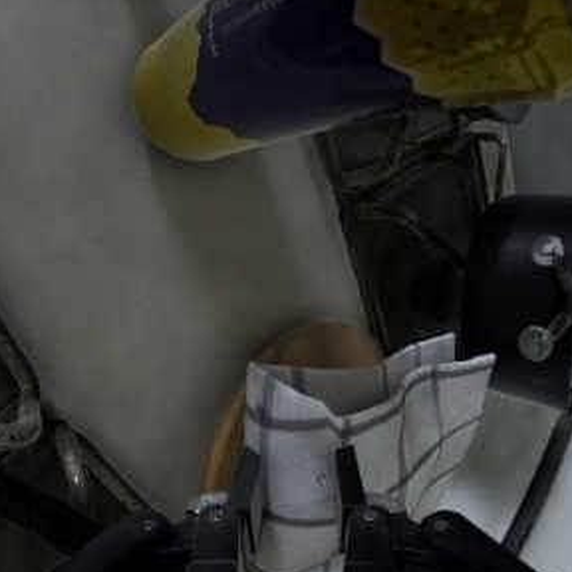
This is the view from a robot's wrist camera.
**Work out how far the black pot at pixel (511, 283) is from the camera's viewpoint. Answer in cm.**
Around 22.3 centimetres.

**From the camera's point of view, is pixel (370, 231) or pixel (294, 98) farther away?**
Pixel (370, 231).

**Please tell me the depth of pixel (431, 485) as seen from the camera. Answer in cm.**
Around 21.0 centimetres.

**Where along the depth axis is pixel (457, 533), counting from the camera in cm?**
Around 8.3 centimetres.

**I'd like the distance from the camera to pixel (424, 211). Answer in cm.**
Around 32.1 centimetres.

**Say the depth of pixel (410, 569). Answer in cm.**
Around 8.6 centimetres.

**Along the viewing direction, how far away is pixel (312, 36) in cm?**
Around 7.4 centimetres.

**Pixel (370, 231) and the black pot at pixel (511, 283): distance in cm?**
Around 10.0 centimetres.

